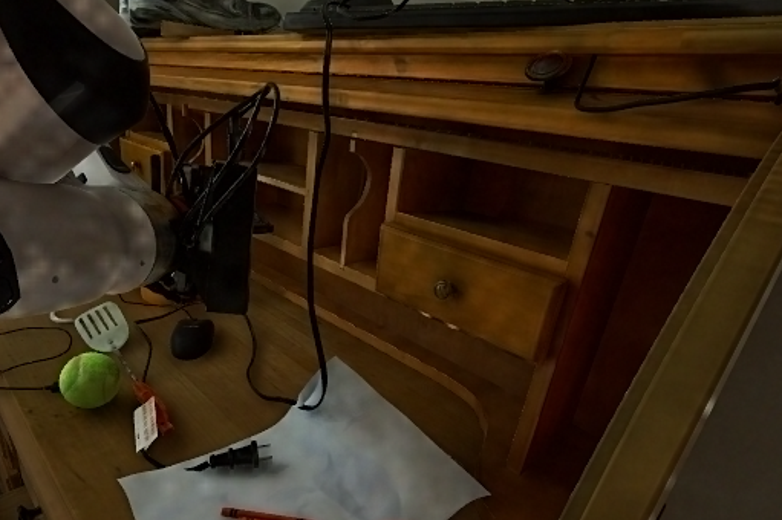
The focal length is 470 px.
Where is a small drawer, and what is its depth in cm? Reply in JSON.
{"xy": [519, 297], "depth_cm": 42.4}
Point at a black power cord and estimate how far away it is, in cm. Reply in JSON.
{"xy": [326, 63], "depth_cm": 45.5}
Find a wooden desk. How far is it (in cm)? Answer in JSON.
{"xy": [700, 130], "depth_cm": 27.2}
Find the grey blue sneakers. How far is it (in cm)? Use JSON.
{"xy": [158, 2], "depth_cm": 73.0}
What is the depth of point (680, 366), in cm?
16.3
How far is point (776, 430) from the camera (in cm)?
51.2
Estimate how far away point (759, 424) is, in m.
0.521
